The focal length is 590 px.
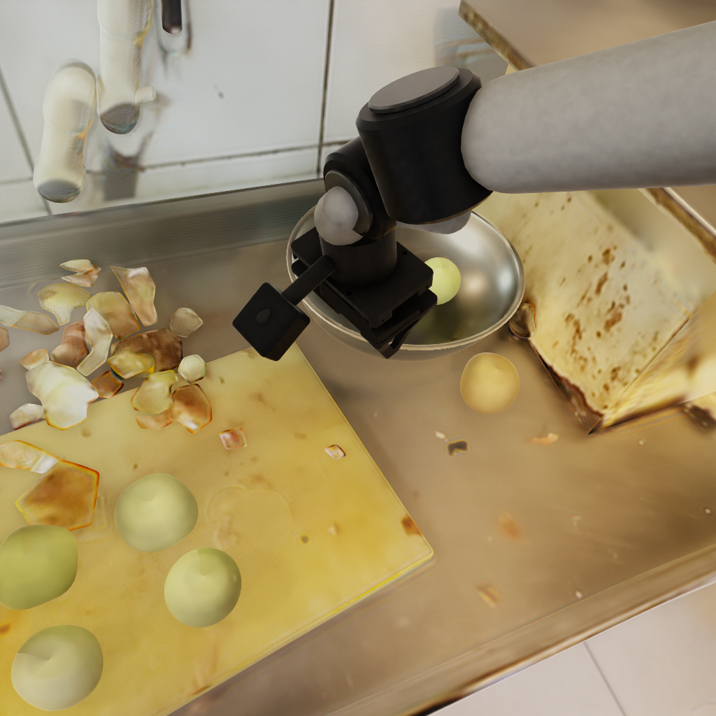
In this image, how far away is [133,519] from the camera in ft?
1.519

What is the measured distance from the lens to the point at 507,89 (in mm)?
257

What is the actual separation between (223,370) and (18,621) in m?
0.277

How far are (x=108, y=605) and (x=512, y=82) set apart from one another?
463mm

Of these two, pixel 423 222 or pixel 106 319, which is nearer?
pixel 423 222

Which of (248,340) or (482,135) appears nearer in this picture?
(482,135)

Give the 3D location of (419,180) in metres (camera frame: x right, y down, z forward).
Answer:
(0.030, -0.086, 0.285)

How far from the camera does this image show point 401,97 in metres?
0.279

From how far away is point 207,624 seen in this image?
17.26 inches

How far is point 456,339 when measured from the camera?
0.674 m

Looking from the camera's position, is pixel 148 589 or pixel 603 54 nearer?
pixel 603 54

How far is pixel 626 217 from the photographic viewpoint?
53.0 centimetres

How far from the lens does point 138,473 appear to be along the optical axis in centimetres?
53.6

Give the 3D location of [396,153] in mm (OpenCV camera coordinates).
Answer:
(18, -97, 280)

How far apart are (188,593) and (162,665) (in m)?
0.066

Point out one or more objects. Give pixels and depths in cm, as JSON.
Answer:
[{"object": "brown vegetable peel", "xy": [189, 414], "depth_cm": 57.5}, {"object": "peeled vegetable", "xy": [163, 516], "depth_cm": 46.6}]

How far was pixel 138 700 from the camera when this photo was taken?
16.93 inches

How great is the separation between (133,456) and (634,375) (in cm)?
47.5
